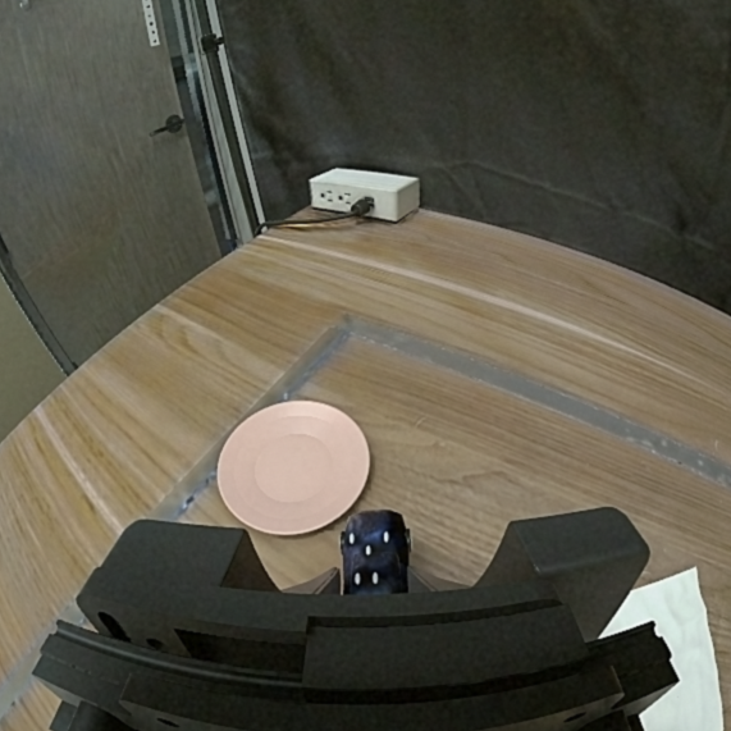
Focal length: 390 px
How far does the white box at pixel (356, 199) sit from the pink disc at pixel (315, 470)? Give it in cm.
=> 37.8
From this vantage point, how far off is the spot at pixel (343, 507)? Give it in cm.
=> 20.5
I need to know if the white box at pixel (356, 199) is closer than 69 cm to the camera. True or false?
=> True.
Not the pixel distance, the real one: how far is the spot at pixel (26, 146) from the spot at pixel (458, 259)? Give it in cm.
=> 148.7
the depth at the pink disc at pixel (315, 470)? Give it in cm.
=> 23.0
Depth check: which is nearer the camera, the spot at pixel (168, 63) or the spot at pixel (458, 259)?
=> spot at pixel (458, 259)
